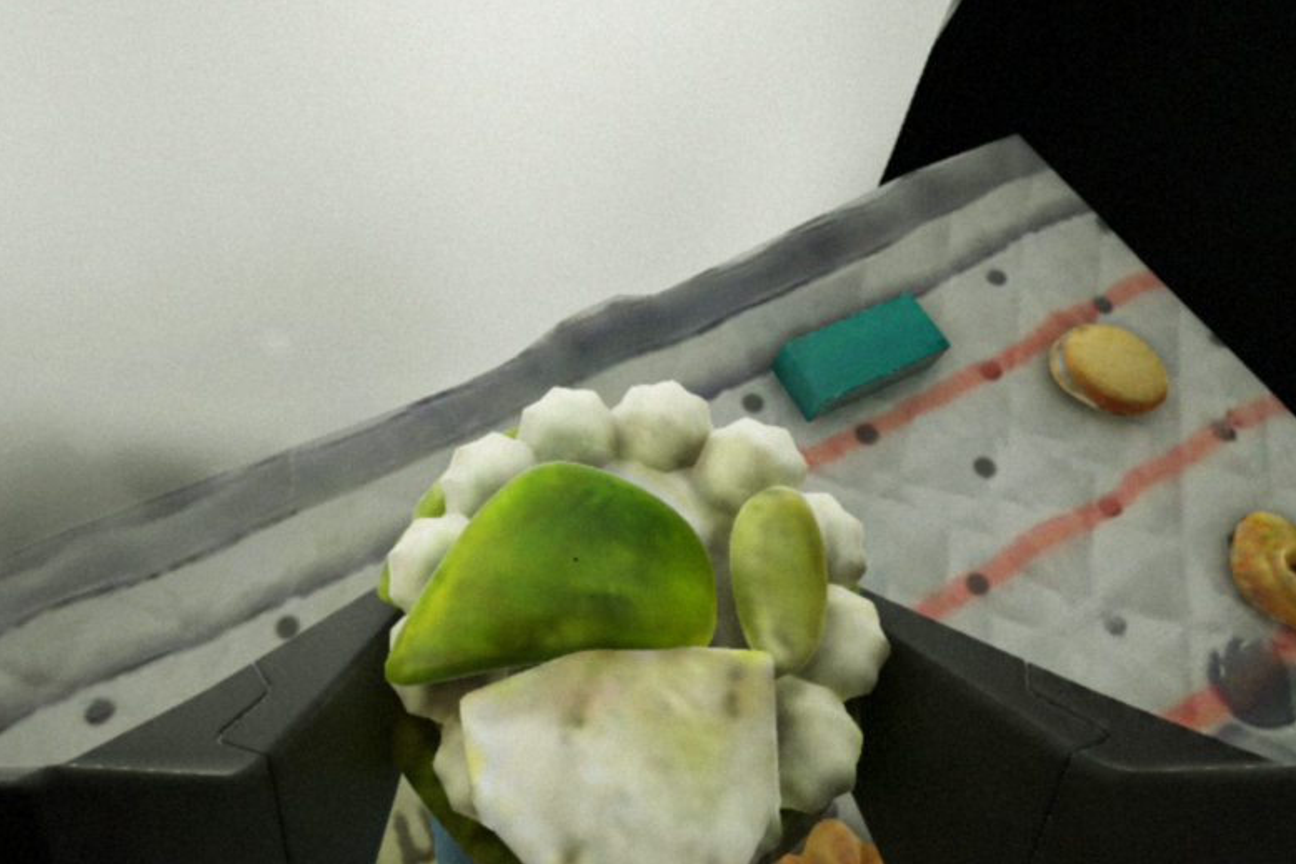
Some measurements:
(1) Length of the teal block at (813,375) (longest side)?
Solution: About 0.06 metres.
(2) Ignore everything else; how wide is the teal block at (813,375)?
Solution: About 0.03 metres.
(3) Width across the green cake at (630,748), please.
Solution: About 0.06 metres.
